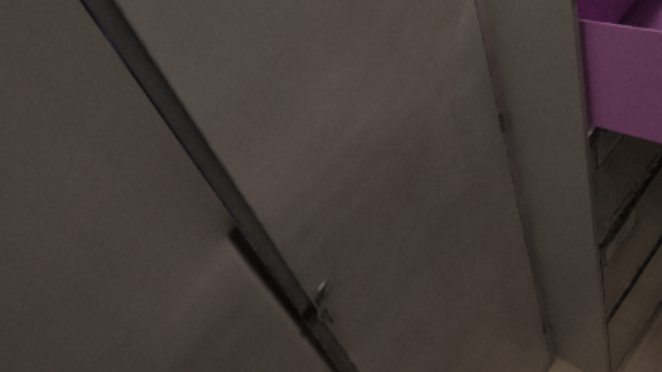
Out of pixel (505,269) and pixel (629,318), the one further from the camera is pixel (629,318).
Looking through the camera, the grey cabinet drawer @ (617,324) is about 1.63 m away.
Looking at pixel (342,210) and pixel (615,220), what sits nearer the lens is pixel (342,210).
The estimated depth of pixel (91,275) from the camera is 0.69 m.
